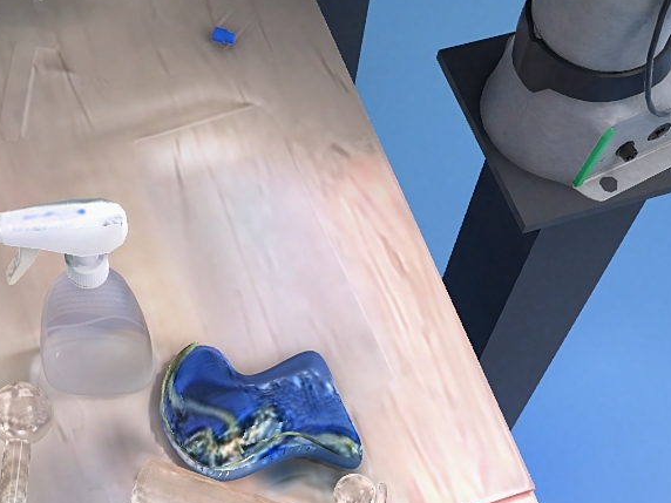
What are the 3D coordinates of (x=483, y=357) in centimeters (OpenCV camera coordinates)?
(16.6, 11.9, 144.6)

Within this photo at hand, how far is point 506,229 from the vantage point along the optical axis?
1.28m

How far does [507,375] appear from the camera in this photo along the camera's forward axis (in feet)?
5.02

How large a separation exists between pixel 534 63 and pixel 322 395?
0.31 meters

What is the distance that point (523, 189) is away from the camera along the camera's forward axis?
3.608ft

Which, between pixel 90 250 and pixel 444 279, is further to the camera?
pixel 444 279

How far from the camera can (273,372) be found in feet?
3.21

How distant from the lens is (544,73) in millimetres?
1024

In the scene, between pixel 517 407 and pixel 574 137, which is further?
pixel 517 407

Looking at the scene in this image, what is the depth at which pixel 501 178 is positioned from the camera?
1.10 m

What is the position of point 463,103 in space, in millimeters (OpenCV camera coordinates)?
(113, -130, 1142)

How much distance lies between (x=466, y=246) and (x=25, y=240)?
0.70 metres

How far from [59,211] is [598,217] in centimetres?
61.0

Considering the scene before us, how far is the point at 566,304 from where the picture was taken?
139.3cm

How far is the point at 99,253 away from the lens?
2.661 feet

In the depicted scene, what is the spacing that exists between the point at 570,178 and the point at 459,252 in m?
0.34

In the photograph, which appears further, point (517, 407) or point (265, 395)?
point (517, 407)

